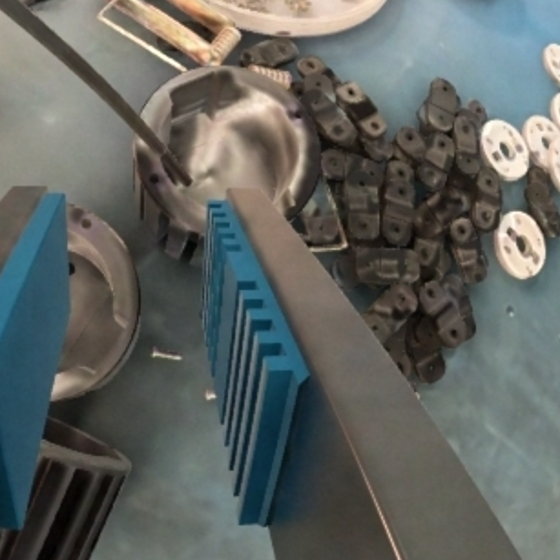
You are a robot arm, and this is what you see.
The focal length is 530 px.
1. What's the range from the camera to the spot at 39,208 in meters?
0.067
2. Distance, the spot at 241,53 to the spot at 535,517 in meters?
0.208
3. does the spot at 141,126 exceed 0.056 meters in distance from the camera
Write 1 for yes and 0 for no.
1
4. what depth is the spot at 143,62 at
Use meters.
0.174
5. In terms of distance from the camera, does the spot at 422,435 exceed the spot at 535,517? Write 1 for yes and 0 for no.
0
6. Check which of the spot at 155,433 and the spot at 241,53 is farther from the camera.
spot at 241,53
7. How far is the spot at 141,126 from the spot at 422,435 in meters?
0.102
